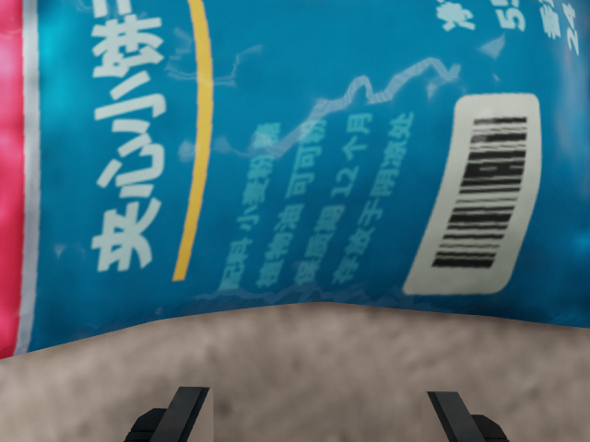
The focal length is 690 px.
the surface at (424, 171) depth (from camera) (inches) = 6.4
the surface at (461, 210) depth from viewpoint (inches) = 6.6
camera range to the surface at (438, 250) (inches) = 6.8
